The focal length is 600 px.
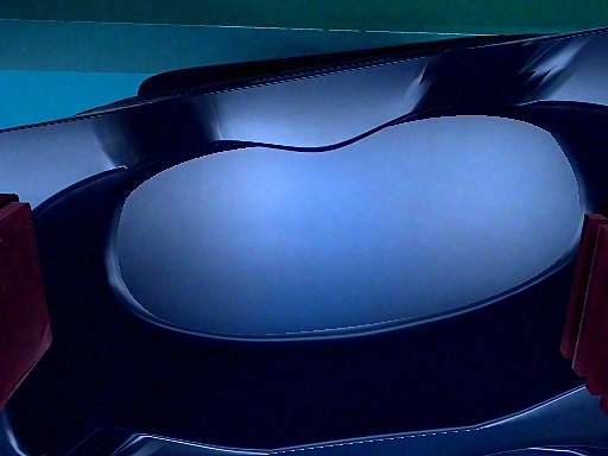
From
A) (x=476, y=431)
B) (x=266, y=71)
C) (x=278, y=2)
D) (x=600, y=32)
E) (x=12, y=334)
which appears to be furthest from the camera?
(x=278, y=2)

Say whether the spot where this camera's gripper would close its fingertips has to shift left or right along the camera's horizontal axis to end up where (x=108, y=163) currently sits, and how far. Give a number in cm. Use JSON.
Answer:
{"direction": "left", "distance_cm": 4.3}

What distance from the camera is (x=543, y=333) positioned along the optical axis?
18.7cm

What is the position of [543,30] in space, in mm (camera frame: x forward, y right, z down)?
(427, 171, -141)

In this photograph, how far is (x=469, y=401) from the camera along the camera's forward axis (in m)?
0.178

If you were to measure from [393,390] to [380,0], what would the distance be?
1.050ft

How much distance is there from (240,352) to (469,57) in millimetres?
128

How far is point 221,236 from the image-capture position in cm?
20.6

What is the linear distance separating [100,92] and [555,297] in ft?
1.212

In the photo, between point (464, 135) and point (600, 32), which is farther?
point (464, 135)

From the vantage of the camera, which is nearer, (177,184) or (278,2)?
(177,184)

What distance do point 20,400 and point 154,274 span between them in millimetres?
67

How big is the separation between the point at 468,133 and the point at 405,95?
0.052 meters

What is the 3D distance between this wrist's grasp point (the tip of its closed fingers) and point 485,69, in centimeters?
7.6

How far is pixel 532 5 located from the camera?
423 millimetres

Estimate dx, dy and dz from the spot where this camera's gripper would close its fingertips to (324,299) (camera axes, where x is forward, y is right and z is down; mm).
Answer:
(131, 7, 19)

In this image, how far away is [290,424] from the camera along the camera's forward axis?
183 mm

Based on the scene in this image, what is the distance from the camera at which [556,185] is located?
0.646 feet

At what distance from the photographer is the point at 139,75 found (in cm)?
44.7

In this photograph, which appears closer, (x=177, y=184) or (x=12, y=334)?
(x=12, y=334)

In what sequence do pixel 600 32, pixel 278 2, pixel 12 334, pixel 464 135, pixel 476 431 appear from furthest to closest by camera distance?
1. pixel 278 2
2. pixel 464 135
3. pixel 476 431
4. pixel 600 32
5. pixel 12 334

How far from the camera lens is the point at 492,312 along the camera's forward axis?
0.206 meters

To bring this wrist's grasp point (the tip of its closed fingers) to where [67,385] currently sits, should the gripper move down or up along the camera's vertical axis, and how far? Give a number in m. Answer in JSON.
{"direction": "down", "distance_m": 0.039}

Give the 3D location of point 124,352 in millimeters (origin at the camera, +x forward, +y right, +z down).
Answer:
(199, -60, 41)

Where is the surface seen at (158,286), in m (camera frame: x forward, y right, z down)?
(0.212, -0.052, 0.021)

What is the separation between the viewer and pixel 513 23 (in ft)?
1.400

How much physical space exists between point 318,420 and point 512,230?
9.0 cm
